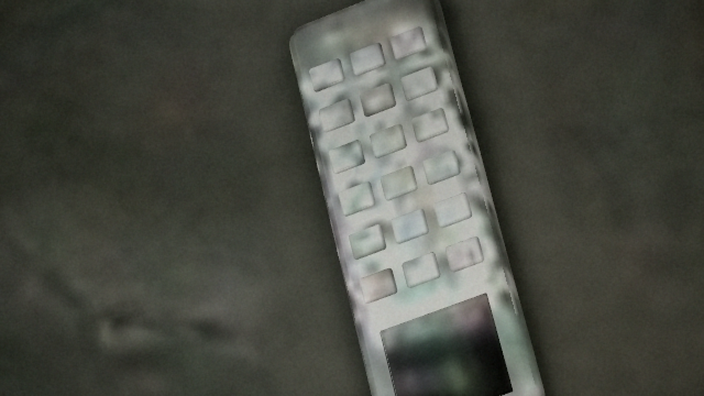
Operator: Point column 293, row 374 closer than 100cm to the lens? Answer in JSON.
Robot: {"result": true}
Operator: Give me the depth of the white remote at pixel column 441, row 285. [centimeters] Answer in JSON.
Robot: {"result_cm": 63.5}
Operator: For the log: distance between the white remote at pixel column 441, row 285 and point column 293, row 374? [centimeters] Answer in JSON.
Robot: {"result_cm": 4.9}
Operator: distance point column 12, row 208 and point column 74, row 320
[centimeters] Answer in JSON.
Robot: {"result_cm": 4.4}
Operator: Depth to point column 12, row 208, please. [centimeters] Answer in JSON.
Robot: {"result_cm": 68.4}
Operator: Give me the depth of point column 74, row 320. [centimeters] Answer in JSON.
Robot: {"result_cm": 66.1}
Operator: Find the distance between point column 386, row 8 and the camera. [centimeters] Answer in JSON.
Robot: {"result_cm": 67.6}
